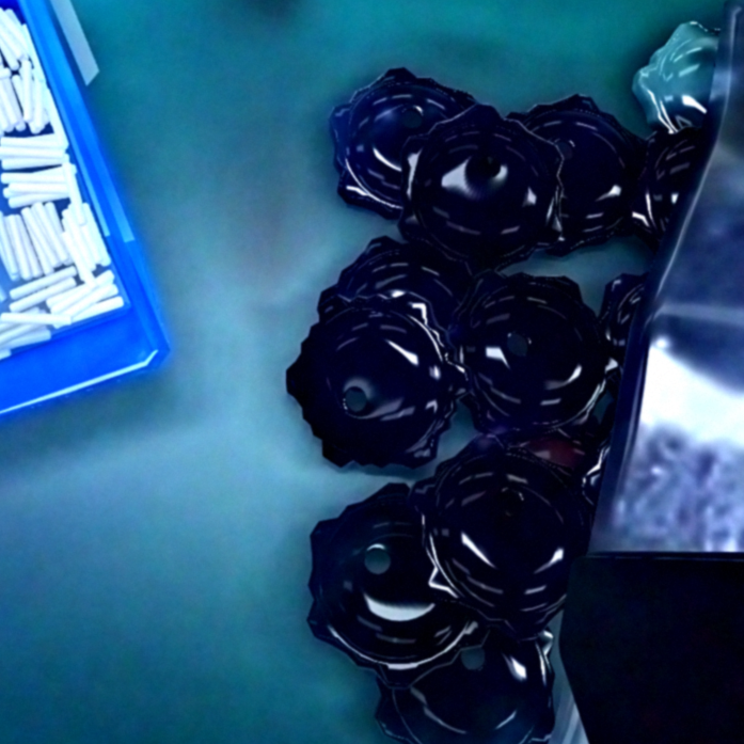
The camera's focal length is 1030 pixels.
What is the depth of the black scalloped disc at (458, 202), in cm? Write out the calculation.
True span ≈ 5.0 cm
Edges: (399, 232), (560, 153)
Span in the image = √((560 - 399)² + (232 - 153)²) = 179 px
Distance from the camera = focal length · true span / span in the image = 1030 · 5.0 / 179 = 28.8 cm
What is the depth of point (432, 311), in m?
0.267
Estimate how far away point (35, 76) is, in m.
0.298
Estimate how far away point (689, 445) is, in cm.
23.2
